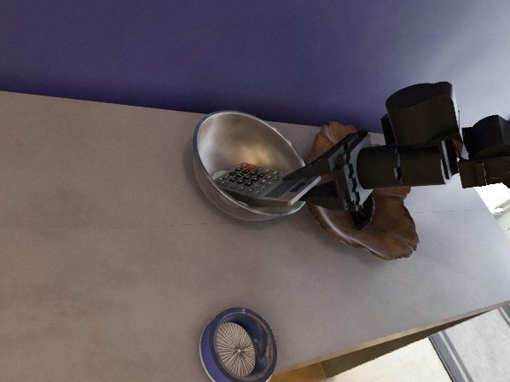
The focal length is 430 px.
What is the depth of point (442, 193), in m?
1.017
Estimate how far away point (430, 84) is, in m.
0.492
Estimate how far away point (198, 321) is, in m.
0.546
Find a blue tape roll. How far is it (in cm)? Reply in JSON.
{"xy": [268, 352], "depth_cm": 53.7}
